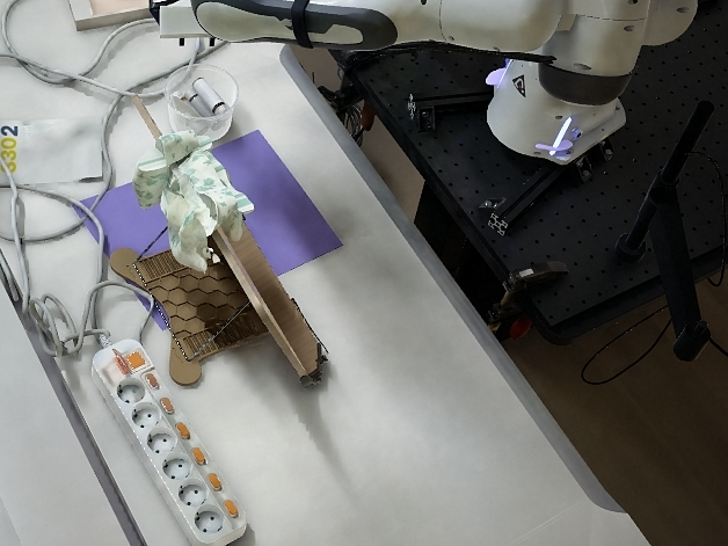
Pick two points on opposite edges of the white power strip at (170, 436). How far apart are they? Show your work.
Physical span: about 7.9 cm
Opposite edges: (139, 455), (191, 424)
Apparent span = sqrt((191 - 139)^2 + (455 - 424)^2) = 61 px
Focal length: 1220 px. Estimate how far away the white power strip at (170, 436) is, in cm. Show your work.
Distance from the camera = focal length * physical span / apparent span = 1220 * 7.9 / 61 = 158.0 cm
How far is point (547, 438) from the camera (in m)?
1.698
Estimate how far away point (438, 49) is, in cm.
139.4
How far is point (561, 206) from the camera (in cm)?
189.5
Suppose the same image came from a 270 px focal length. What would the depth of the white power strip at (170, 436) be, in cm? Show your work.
Distance from the camera = focal length * physical span / apparent span = 270 * 7.9 / 61 = 35.0 cm
